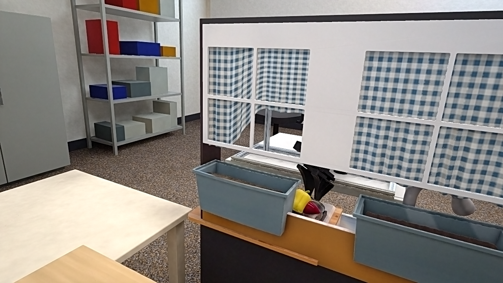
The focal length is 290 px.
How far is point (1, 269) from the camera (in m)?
0.647
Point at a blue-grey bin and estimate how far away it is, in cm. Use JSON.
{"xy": [230, 202], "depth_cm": 70.7}
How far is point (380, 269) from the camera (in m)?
0.572
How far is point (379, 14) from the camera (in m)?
0.503
